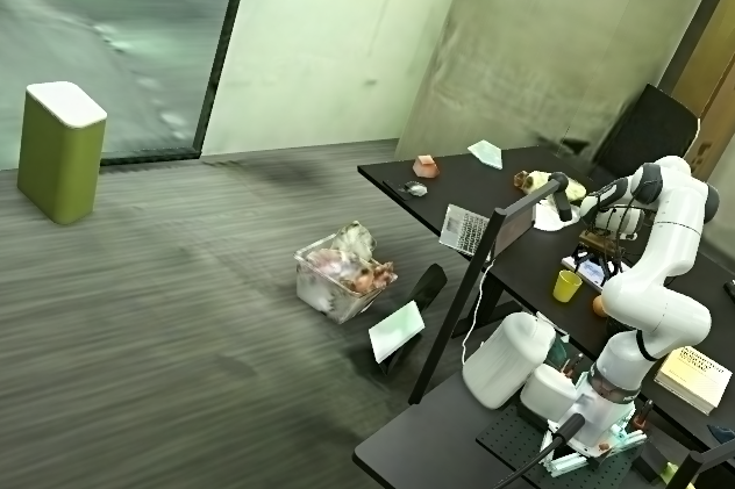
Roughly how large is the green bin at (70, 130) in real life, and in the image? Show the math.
Real size ≈ 57.3 cm
Opposite edges: (54, 222), (68, 82)
Size in pixels = √((68 - 54)² + (222 - 82)²) = 141 px
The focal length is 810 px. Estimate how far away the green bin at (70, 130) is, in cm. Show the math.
Depth = focal length × real size / size in pixels = 810 × 57.3 / 141 = 329.2 cm
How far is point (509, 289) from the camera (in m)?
2.583
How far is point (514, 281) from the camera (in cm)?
262.6
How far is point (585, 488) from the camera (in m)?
1.789
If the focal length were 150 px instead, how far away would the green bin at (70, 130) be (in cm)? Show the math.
Depth = focal length × real size / size in pixels = 150 × 57.3 / 141 = 61.0 cm
